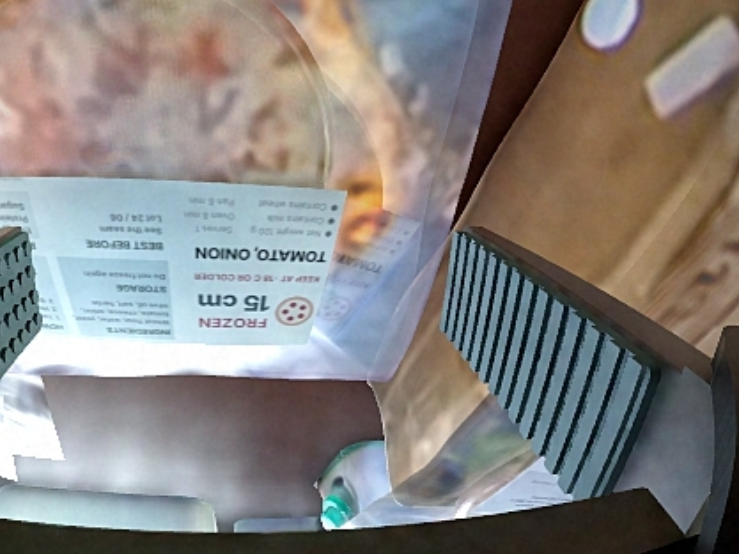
Q1. From this vantage point, how far off is the pizza pouch at [185, 68]? Measure in inches. Roughly is fine.
A1. 5 inches

Q2. How much distance separates the camera from the point at [560, 183]? Measure in inches. Roughly is fine.
A2. 6 inches

Q3. camera to the point at [663, 57] distance pls
Measure in inches. Roughly is fine.
A3. 5 inches

Q4. In this picture, how far from the camera is the point at [162, 69]? Measure in inches. Roughly is fine.
A4. 5 inches

Q5. So how far away from us is the point at [229, 101] in this picture? Measure in inches. Roughly is fine.
A5. 5 inches

Q6. In this picture, how far from the camera is the point at [174, 163]? Measure in inches. Roughly is fine.
A6. 5 inches

